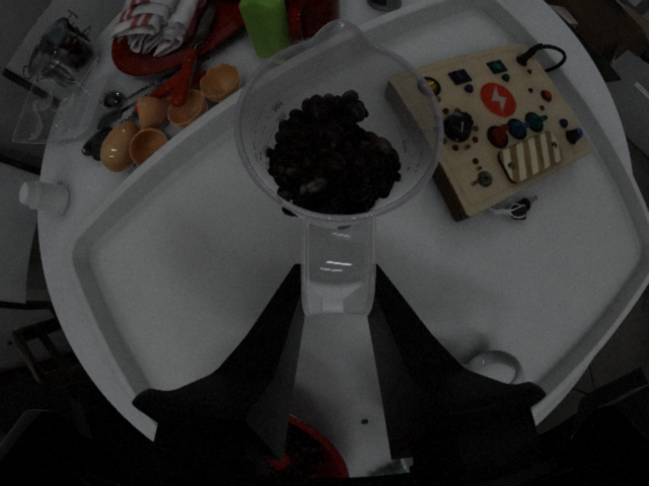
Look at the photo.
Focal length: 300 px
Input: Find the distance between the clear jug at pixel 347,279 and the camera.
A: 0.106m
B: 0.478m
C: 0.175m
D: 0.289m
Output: A: 0.106m
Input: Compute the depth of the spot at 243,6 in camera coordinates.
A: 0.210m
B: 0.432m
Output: A: 0.210m
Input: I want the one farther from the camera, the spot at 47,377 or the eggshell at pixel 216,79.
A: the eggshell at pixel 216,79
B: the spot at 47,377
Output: B: the spot at 47,377
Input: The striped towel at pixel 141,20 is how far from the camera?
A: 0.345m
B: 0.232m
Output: B: 0.232m
